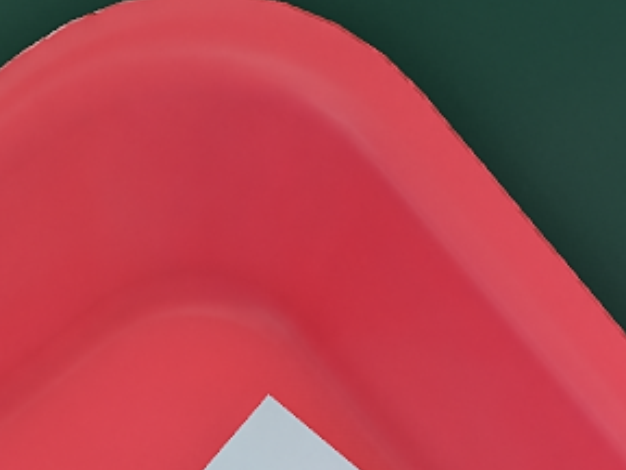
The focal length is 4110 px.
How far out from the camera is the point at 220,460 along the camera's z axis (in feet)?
1.454

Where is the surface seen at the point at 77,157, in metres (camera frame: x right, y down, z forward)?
(-0.025, -0.008, 0.434)

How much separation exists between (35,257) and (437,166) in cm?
4.5

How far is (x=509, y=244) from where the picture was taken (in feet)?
1.398

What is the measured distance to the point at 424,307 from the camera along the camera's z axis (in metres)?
0.433

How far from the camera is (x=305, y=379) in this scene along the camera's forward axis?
44.7 centimetres

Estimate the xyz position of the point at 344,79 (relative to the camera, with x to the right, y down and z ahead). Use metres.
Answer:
(0.003, -0.016, 0.430)

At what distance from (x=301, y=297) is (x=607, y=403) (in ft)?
0.132

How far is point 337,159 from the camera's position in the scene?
43.3cm

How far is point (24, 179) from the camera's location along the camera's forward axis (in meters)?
0.432

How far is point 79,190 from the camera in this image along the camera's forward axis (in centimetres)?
43.7

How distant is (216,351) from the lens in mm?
448

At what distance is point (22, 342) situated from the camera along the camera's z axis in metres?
0.444

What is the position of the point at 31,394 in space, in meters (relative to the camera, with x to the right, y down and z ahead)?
(-0.031, 0.017, 0.447)

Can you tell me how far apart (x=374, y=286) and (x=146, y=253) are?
0.026 meters
